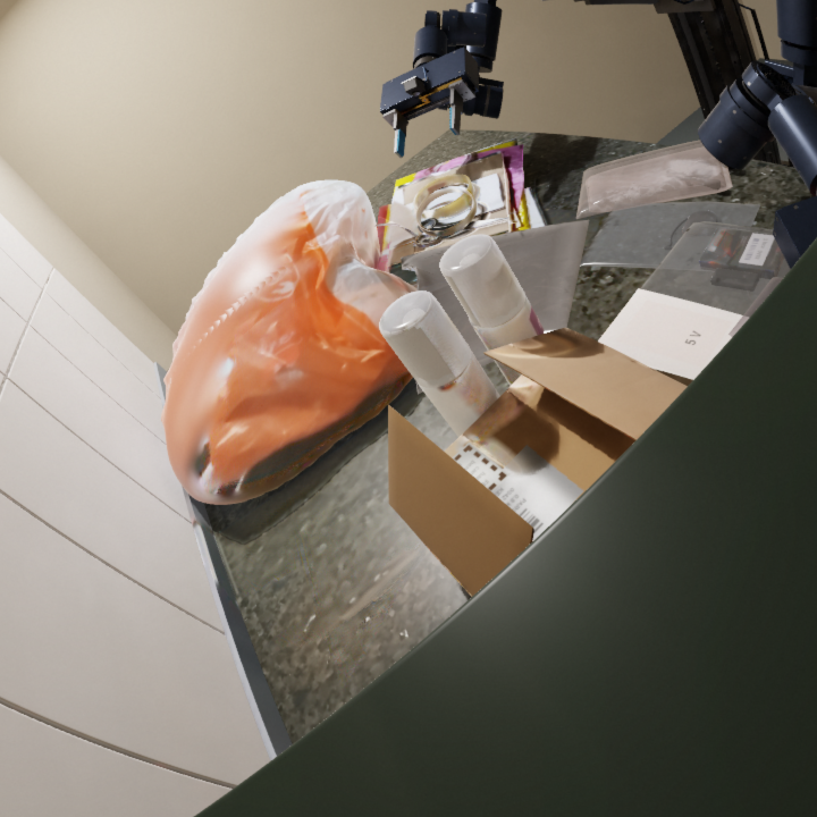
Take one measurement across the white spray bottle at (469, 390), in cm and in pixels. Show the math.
Physical size ≈ 5.1 cm
Edges: (439, 410), (488, 378)
Apparent size = √((488 - 439)² + (410 - 378)²) = 59 px
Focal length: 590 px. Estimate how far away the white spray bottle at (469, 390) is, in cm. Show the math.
Depth = focal length · physical size / apparent size = 590 · 5.1 / 59 = 51.0 cm
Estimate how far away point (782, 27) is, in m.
0.52
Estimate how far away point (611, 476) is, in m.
0.18
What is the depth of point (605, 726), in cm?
13.6
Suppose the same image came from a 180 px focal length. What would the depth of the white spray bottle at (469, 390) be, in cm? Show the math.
Depth = focal length · physical size / apparent size = 180 · 5.1 / 59 = 15.6 cm
